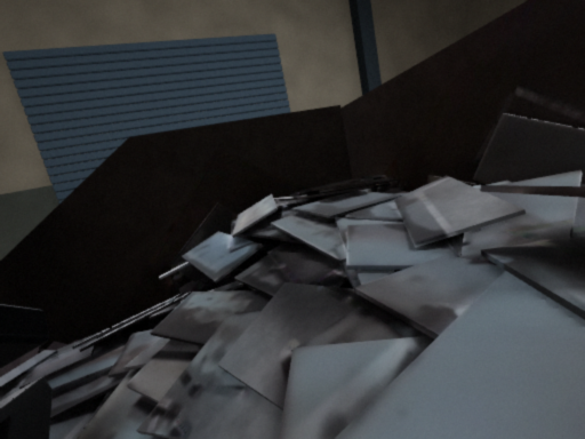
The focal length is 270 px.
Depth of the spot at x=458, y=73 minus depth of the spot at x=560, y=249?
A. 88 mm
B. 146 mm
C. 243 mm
B
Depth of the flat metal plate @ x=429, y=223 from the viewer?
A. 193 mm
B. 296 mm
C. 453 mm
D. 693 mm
A
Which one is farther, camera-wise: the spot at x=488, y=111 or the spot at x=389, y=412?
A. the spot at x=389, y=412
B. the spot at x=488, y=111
B
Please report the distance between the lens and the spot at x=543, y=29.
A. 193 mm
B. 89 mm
A
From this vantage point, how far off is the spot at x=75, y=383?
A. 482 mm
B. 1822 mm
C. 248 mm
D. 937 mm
C
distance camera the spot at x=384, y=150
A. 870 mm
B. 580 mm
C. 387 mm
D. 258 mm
C
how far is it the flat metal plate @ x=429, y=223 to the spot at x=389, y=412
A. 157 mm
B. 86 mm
A
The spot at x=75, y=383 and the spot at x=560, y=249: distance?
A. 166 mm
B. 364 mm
B
